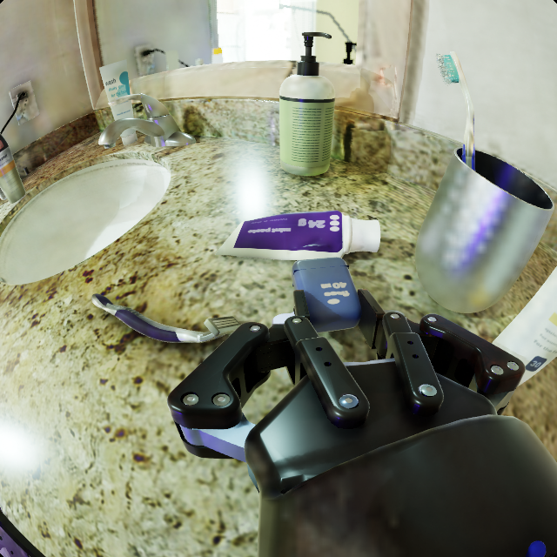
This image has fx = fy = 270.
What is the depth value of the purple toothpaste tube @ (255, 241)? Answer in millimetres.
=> 229
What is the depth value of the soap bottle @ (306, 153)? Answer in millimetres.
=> 299
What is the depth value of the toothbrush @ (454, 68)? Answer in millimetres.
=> 117
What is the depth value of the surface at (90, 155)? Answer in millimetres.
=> 480
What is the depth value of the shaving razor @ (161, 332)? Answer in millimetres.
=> 163
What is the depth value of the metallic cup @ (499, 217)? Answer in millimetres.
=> 109
